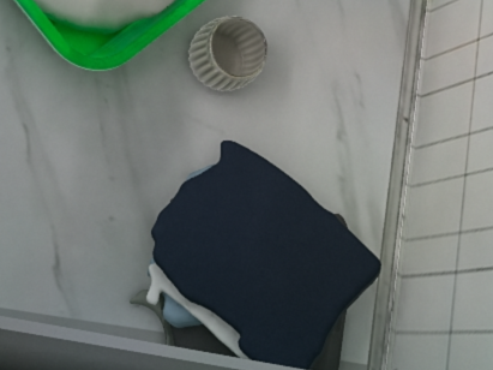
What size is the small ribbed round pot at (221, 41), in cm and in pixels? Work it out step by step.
True span ≈ 10.2 cm
Edges: (200, 80), (255, 25)
Apparent span = sqrt((255 - 200)^2 + (80 - 25)^2) = 78 px
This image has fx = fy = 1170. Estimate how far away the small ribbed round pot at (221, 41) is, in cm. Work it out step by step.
Distance = focal length * true span / apparent span = 1170 * 10.2 / 78 = 153.0 cm
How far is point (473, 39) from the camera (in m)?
1.654
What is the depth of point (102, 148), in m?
1.482
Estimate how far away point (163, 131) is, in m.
1.526
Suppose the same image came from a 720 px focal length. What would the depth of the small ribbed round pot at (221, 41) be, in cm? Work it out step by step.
Distance = focal length * true span / apparent span = 720 * 10.2 / 78 = 94.2 cm
